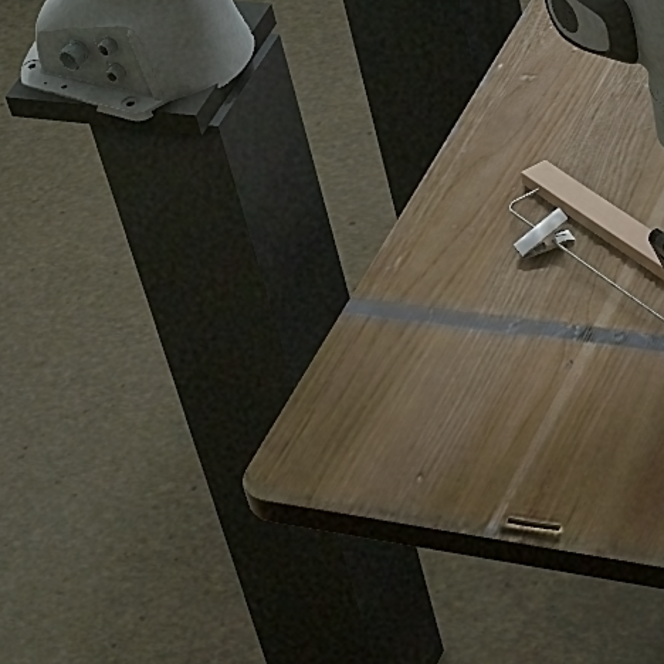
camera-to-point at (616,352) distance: 7.5 feet
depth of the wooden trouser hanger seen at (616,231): 7.8 feet
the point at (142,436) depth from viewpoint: 12.0 feet
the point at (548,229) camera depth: 7.8 feet
